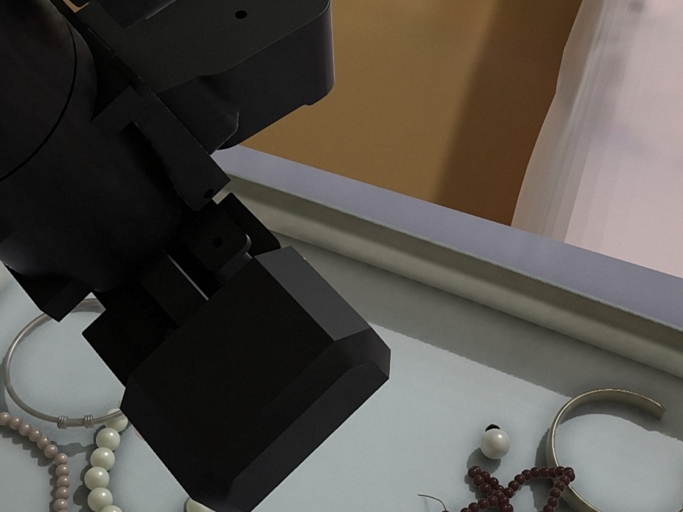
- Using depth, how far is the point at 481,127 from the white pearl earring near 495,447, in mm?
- 1264 mm
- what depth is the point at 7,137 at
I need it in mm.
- 282 mm
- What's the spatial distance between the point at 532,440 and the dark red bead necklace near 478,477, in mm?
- 34 mm
